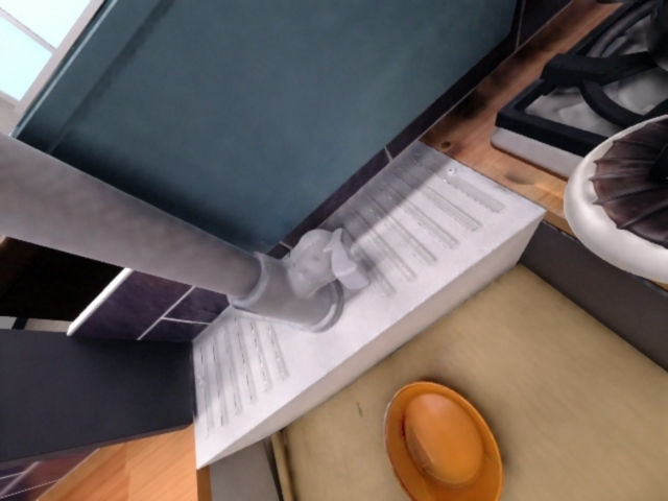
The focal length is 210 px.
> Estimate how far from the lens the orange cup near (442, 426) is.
Approx. 7.2 in.
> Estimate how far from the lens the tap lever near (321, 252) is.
Approx. 5.0 in.
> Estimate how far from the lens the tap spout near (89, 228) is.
Approx. 2.6 in.
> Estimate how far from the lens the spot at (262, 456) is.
Approx. 8.9 in.
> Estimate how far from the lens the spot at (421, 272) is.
Approx. 5.9 in.
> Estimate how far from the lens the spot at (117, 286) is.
Approx. 6.3 in.
